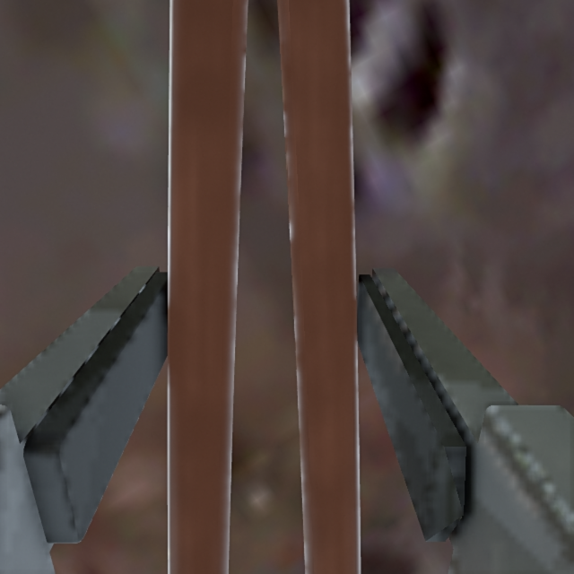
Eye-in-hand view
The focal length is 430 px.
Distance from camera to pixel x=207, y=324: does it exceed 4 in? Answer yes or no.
No
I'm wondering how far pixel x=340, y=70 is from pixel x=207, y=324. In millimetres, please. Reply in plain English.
In the real scene, pixel x=207, y=324 and pixel x=340, y=70 are separated by 45 mm, point to point.
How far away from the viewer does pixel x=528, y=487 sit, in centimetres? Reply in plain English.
Measured from the camera, pixel x=528, y=487 is 3.0 cm away.
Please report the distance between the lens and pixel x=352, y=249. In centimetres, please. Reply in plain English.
Seen from the camera, pixel x=352, y=249 lies at a depth of 7.5 cm.
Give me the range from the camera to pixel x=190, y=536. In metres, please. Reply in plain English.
Measured from the camera, pixel x=190, y=536 is 0.074 m away.
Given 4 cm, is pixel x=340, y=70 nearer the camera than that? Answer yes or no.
No
